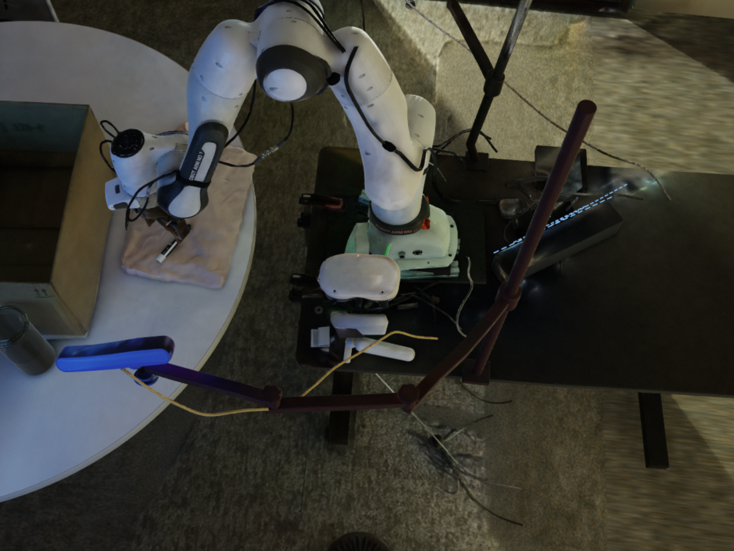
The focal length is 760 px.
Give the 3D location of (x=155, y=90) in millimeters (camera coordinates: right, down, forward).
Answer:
(-581, -510, 2094)

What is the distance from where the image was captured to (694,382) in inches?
67.37

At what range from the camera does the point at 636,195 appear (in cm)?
194.2

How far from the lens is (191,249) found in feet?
6.084

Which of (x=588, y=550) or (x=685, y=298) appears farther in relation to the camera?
(x=588, y=550)

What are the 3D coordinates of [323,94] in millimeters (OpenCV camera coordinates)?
(-171, -716, 3019)

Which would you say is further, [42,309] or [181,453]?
[181,453]

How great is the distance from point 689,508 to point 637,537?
192 millimetres

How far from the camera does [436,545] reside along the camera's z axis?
7.355ft

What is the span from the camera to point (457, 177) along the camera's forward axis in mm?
1956

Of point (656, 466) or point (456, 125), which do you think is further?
point (456, 125)

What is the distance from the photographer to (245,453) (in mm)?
2353

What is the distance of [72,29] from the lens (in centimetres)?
219.1

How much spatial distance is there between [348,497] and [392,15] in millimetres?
2003

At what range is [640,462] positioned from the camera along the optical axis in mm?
2370

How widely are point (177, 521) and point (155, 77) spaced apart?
1.284 metres

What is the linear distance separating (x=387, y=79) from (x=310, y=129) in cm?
163.1

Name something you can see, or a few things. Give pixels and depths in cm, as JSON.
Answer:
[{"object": "white elongated block", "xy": [353, 328], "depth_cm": 169.6}, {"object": "headset", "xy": [355, 280], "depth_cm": 156.5}, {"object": "long dark grey box", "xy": [559, 244], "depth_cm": 179.8}, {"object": "transparent cup", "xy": [40, 353], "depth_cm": 164.9}]
